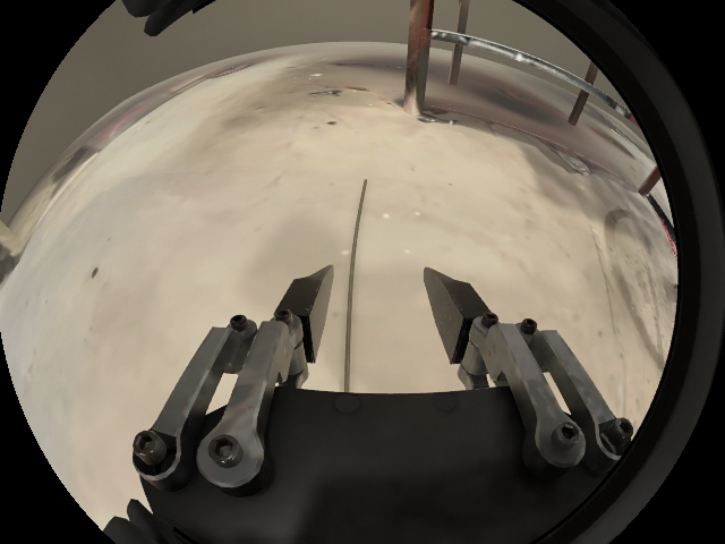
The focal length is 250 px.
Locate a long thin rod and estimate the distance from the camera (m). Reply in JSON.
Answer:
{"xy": [347, 377], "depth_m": 0.276}

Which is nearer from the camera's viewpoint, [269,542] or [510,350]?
[269,542]

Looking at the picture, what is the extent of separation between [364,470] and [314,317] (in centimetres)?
5.7

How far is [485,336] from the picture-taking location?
0.064m

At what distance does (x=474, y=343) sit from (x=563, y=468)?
0.049 m

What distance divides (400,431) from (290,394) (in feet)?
0.073

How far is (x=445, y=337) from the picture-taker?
0.300 ft

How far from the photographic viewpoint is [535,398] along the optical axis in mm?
35

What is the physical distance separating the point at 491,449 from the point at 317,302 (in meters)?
0.071

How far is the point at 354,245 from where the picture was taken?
381 mm

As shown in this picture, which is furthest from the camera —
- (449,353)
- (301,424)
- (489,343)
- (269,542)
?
(449,353)

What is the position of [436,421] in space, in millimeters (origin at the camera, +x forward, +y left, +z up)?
(40, -14, -28)

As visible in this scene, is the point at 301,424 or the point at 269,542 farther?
the point at 301,424

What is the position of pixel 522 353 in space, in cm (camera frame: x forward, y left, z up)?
(4.7, -3.6, -1.8)

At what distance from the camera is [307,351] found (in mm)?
82

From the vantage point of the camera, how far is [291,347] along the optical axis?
65 millimetres

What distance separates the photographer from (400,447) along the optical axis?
3.5cm

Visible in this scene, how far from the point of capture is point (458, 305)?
0.082 meters
